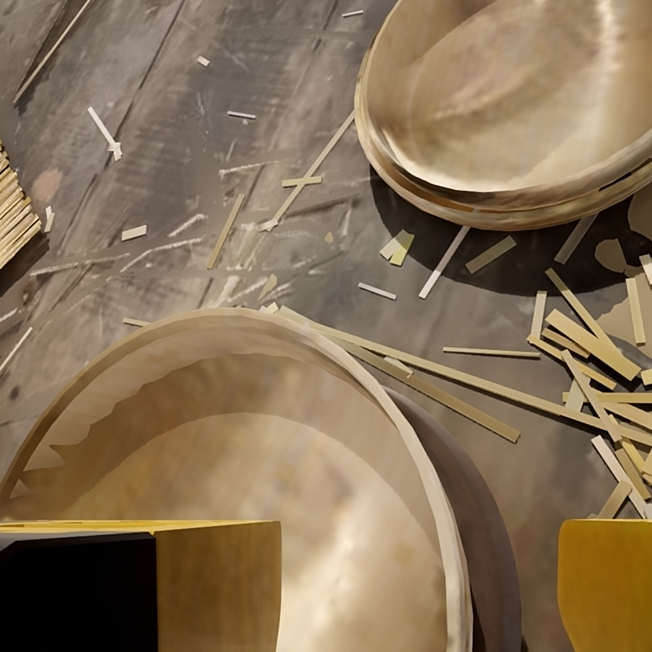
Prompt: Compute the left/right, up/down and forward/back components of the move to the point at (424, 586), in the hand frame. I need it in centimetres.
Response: Right by 1.3 cm, down by 4.0 cm, forward by 7.0 cm

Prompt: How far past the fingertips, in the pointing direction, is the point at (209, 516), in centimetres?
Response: 10.7 cm

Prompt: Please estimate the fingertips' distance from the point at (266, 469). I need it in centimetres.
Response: 11.1 cm

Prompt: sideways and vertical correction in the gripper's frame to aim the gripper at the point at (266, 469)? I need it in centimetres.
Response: Left by 3.2 cm, down by 2.0 cm

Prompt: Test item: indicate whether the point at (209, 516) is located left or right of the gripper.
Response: Left

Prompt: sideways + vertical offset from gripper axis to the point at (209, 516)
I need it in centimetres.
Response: Left by 5.1 cm, down by 3.6 cm

